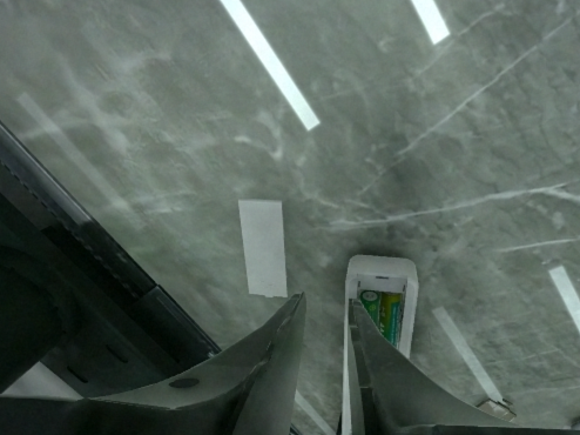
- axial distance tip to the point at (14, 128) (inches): 3.0
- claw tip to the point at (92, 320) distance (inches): 5.6
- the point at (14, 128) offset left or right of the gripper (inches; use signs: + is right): -6.6
